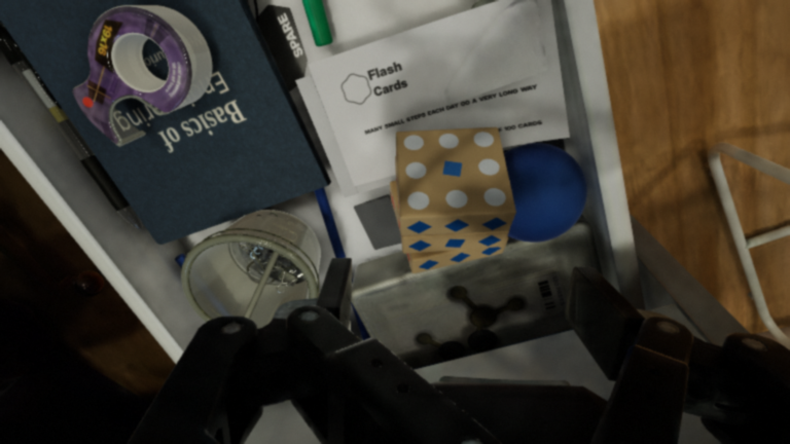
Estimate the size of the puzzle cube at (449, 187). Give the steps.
Actual span ≈ 7.7 cm
Opposite edges: (437, 129), (466, 262)
Apparent span = √((466 − 437)² + (262 − 129)²) = 136 px
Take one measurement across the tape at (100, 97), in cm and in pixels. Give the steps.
Actual span ≈ 7.4 cm
Opposite edges: (78, 104), (195, 26)
Apparent span = √((195 − 78)² + (104 − 26)²) = 141 px
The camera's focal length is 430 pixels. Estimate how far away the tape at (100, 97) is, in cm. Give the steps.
Depth = focal length × actual span ÷ apparent span = 430 × 7.4 ÷ 141 = 22.6 cm
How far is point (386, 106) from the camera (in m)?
0.25
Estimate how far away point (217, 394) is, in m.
0.09
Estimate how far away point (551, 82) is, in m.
0.22
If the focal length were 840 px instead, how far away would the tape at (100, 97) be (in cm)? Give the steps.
Depth = focal length × actual span ÷ apparent span = 840 × 7.4 ÷ 141 = 44.1 cm
